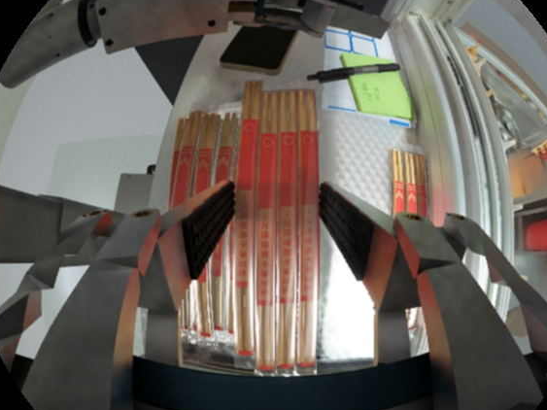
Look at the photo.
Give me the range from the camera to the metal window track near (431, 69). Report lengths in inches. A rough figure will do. 7in
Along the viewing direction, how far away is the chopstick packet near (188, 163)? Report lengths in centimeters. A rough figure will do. 17cm
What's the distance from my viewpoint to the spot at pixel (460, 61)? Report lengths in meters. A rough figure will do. 0.17m
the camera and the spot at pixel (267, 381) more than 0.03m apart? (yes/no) no
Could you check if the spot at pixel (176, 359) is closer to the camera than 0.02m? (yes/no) no
